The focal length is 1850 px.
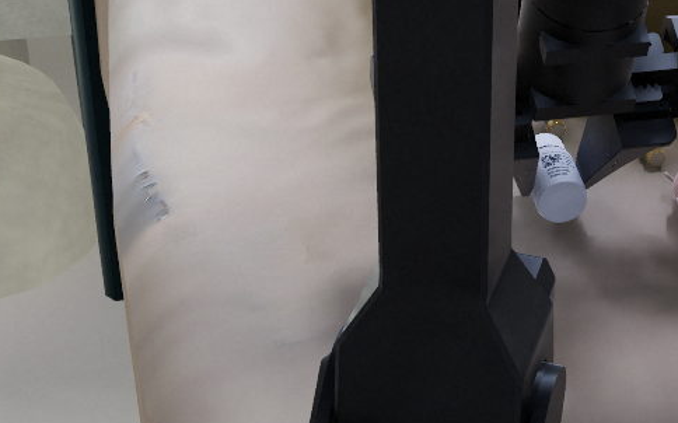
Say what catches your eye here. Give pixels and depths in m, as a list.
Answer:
- white pill bottle (556, 175): 0.938 m

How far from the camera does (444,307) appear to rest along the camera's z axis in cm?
63.2

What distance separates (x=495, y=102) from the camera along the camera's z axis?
0.58m

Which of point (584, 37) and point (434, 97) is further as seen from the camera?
point (584, 37)

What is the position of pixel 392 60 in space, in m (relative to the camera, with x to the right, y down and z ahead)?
(0.017, -0.047, 0.579)

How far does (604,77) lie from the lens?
0.85m

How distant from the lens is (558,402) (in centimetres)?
67.4

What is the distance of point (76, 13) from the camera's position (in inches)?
57.90

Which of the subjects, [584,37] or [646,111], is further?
[646,111]

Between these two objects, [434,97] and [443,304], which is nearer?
[434,97]

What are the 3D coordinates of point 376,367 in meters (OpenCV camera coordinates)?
(0.013, 0.055, 0.653)

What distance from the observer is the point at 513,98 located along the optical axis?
0.61 m

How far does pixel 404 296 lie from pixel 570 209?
0.33 meters

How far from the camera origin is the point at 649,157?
100.0 centimetres

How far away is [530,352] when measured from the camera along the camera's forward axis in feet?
2.12

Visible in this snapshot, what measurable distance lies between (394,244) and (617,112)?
278 millimetres

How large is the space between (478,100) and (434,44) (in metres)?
0.02

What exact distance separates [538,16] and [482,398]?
0.24 meters
